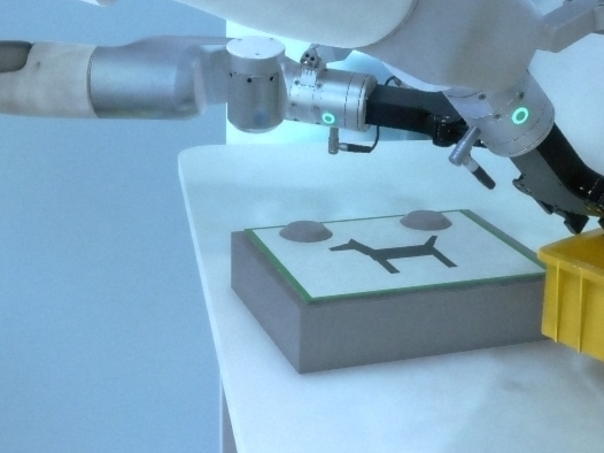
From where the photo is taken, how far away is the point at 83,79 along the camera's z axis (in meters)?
1.163

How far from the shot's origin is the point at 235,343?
96.6 cm

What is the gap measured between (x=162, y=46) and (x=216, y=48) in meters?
0.056

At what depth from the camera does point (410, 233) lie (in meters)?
1.056

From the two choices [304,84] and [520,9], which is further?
[304,84]

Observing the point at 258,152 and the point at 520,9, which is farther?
the point at 258,152

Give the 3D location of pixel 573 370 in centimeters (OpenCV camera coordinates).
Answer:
(21.9, 11.7, 93.1)

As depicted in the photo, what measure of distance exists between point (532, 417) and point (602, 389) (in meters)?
0.081

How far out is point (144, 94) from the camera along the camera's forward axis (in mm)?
1153

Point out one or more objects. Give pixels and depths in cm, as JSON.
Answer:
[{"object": "slab", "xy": [315, 347], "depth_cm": 90.8}, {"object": "grey rectangular block", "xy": [349, 274], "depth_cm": 95.7}]

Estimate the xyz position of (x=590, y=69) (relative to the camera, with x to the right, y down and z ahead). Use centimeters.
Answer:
(37.6, -20.4, 150.1)

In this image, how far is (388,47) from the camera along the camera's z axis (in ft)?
2.067

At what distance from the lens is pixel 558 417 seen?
855 millimetres

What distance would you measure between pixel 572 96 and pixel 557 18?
73.9 centimetres

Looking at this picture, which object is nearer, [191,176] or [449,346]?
[449,346]

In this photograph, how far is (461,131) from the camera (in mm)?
1073

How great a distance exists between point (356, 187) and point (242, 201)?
0.149 metres

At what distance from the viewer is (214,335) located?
102.2 cm
